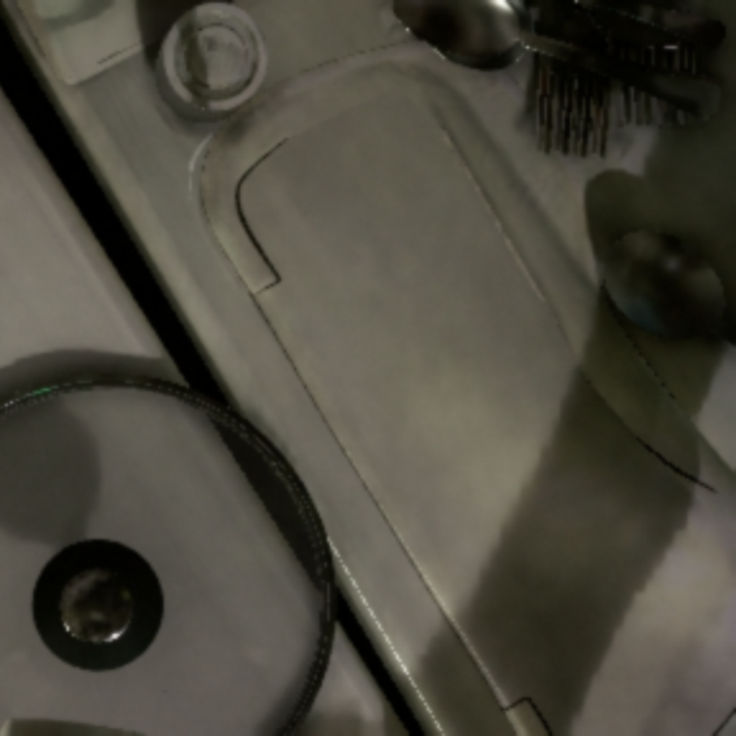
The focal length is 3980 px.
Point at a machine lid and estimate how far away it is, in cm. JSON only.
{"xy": [405, 223], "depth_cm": 166.3}
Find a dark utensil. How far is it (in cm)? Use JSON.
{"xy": [698, 106], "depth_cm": 164.9}
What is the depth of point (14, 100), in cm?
258.0
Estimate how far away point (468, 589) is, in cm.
165.5
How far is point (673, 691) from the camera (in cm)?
164.6
